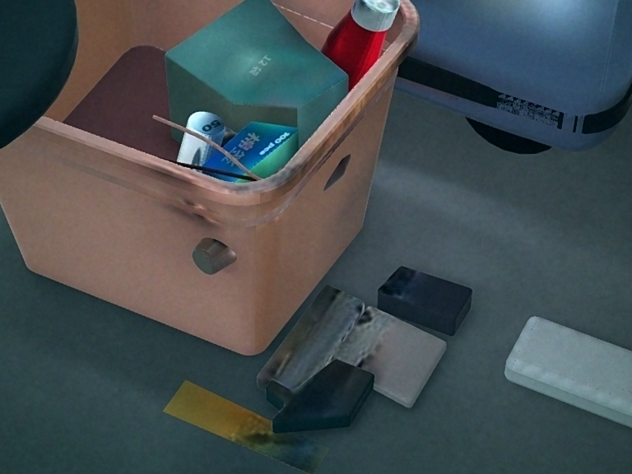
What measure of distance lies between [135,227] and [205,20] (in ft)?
0.933

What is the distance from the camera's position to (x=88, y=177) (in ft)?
4.552

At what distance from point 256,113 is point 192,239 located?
129 mm

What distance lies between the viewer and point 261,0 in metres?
1.507

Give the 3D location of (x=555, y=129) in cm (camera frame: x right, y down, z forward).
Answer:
(23.6, -10.6, 155.1)

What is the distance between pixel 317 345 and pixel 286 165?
25.6cm

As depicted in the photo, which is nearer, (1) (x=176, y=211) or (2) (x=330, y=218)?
(1) (x=176, y=211)

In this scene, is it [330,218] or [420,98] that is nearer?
[330,218]

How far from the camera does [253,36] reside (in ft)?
4.825

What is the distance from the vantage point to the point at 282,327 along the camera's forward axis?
60.45 inches

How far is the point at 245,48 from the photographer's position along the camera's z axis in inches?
57.46

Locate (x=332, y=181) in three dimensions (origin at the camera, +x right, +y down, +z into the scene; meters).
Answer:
(0.015, -0.051, 1.438)

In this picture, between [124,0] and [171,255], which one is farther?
[124,0]

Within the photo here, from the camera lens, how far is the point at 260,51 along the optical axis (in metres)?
1.456

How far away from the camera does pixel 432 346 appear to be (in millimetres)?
1506

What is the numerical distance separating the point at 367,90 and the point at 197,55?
179 mm

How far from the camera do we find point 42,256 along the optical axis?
1.549 meters
